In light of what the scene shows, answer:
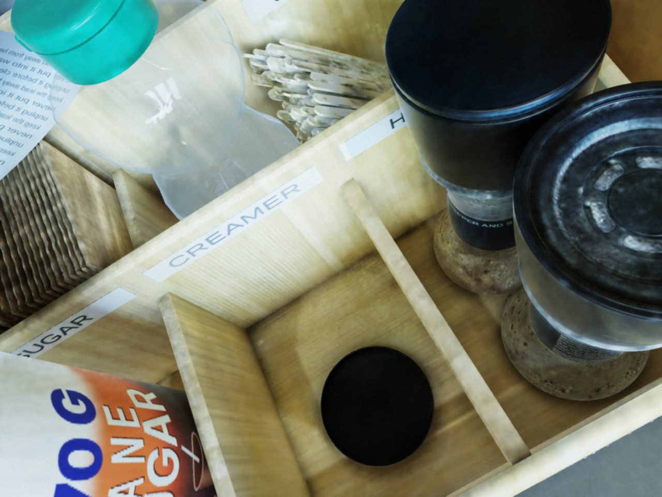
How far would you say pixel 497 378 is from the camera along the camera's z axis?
0.758 ft

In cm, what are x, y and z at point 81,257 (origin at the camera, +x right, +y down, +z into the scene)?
(-10.0, 0.4, 19.0)

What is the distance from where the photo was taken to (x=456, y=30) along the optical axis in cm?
13.1

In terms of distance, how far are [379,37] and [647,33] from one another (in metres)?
0.13

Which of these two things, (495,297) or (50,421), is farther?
(495,297)

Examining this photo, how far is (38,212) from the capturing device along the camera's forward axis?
20.0 cm

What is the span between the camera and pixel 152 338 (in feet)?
0.80

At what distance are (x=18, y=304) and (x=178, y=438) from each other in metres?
0.09

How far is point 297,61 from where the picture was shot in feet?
0.69

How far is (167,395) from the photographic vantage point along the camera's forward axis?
0.634ft

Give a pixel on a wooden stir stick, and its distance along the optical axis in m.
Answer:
(337, 88), 0.211 m

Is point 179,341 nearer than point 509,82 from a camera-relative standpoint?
No

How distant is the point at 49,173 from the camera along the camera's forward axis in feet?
0.66

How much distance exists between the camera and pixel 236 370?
9.34 inches

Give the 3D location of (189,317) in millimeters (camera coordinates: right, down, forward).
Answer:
(-66, 32, 222)

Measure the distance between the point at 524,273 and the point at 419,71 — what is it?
2.45 inches

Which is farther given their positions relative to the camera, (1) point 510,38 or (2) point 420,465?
(2) point 420,465

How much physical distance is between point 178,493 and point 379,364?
11.6 cm
